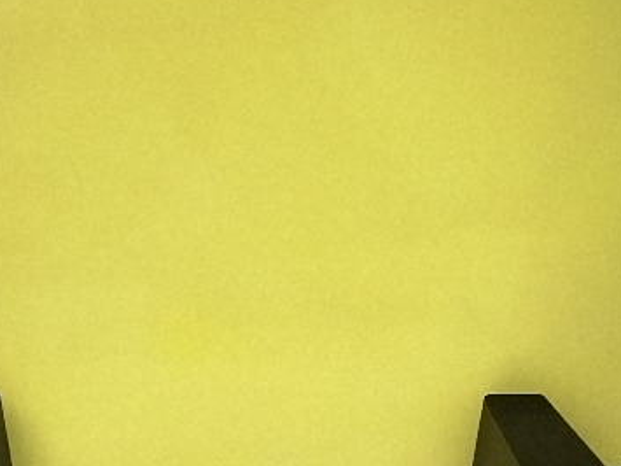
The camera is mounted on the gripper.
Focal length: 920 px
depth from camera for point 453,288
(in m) approximately 0.111 m
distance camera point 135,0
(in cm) approximately 9.1 cm
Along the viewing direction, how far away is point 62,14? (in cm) approximately 9.1 cm
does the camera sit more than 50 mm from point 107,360 yep
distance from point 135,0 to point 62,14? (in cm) approximately 0.8 cm
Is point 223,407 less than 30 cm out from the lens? yep
